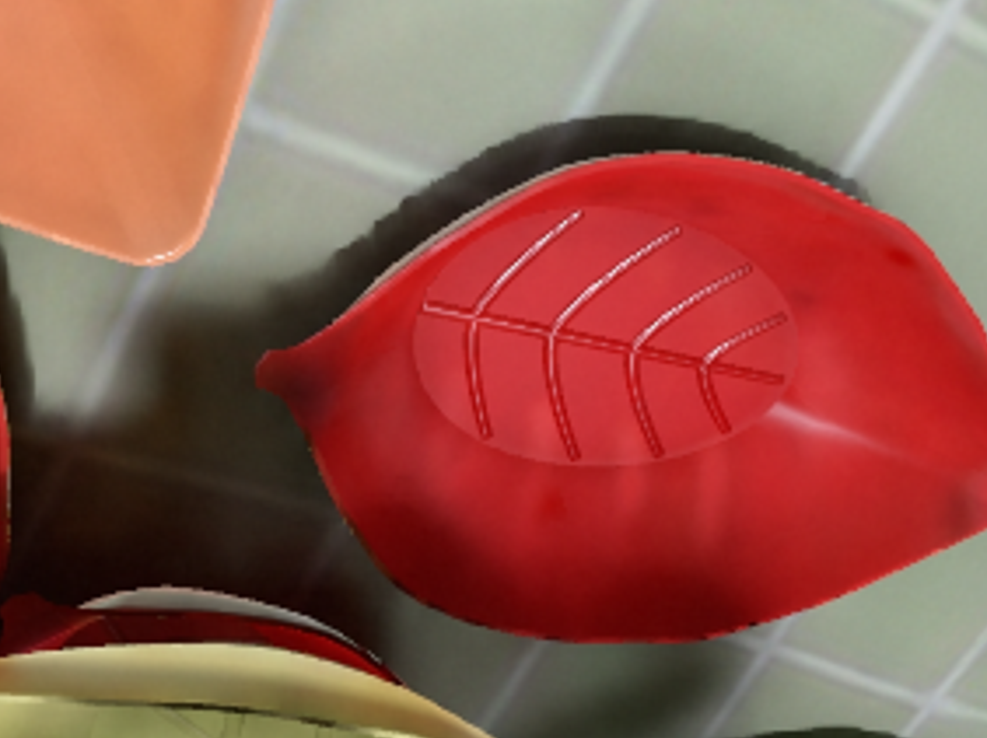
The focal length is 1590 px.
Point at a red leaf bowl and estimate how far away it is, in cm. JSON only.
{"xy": [558, 456], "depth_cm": 23.2}
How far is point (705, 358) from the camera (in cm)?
22.9
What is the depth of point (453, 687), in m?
0.256
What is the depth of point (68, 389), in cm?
20.9
